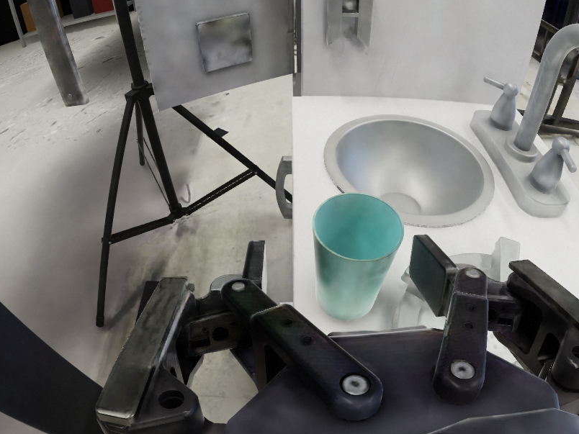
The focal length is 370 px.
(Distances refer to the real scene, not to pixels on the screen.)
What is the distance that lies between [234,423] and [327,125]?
33.5 cm

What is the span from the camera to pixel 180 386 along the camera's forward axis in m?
0.075

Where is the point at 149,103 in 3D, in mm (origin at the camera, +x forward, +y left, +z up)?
(637, 264, 216)

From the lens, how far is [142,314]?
0.095 metres

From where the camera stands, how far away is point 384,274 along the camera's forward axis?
0.618 feet

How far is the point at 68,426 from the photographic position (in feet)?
0.925

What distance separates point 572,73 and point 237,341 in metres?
1.429

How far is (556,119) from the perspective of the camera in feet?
3.595

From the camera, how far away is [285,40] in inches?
23.36

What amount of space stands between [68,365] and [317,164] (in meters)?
0.319

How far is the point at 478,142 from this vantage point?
35.2 cm

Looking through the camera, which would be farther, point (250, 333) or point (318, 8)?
point (318, 8)

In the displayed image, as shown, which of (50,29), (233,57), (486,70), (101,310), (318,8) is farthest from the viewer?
(101,310)

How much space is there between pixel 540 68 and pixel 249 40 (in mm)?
442

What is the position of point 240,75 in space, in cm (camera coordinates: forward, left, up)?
(59.8, 8.5, 24.5)

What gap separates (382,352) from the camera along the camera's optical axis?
0.293 ft

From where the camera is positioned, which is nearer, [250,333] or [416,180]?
[250,333]
